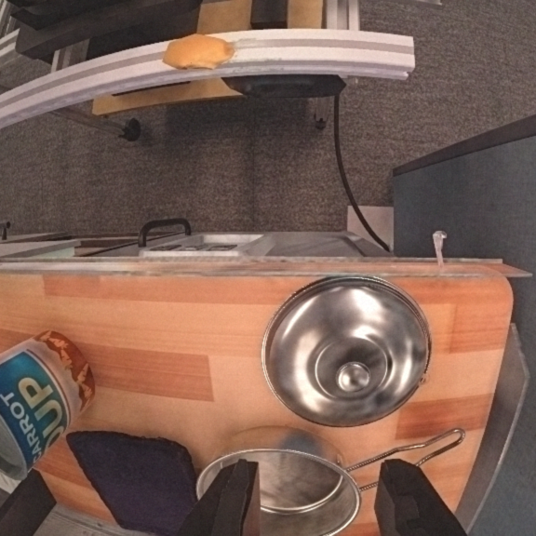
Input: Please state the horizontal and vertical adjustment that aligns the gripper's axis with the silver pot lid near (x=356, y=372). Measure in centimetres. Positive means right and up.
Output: (1.8, 1.1)
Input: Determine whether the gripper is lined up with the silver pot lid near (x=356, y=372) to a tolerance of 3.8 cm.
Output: Yes
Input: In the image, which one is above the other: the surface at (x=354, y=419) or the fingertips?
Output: The surface at (x=354, y=419)
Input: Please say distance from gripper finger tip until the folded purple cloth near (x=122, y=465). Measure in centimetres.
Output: 17.2
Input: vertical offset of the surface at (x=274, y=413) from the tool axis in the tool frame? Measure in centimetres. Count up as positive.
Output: -2.8
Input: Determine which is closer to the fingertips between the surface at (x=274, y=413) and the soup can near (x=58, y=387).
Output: surface at (x=274, y=413)
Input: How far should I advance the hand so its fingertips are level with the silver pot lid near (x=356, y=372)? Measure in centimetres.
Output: 5.9
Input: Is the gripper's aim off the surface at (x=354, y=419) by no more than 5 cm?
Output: Yes
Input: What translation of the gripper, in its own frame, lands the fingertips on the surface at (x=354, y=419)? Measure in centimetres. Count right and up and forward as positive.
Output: (2.0, -2.6, 7.1)
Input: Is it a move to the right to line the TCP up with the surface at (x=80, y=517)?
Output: No
